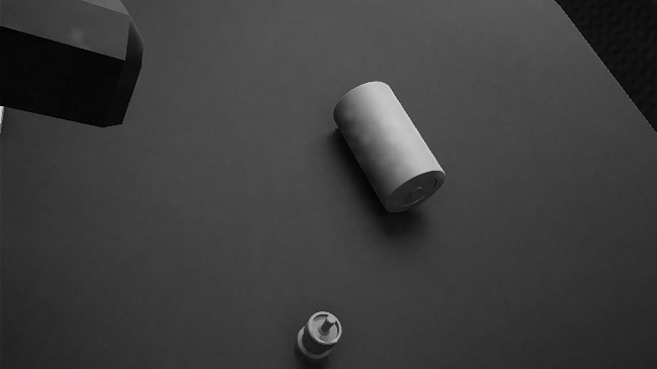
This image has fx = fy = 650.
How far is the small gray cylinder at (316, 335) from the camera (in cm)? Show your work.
Physical size ~ 1.3 cm
Endpoints: (304, 326), (332, 347)
Apparent size = sqrt((332 - 304)**2 + (347 - 326)**2) = 35 px
Distance = focal length * physical size / apparent size = 650 * 1.3 / 35 = 24.1 cm
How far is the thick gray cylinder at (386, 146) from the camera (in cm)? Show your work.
Physical size ~ 6.5 cm
Endpoints: (350, 90), (422, 202)
Apparent size = sqrt((422 - 350)**2 + (202 - 90)**2) = 133 px
Distance = focal length * physical size / apparent size = 650 * 6.5 / 133 = 31.8 cm
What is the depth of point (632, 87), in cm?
71.7
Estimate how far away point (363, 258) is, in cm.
29.2
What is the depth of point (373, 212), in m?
0.312
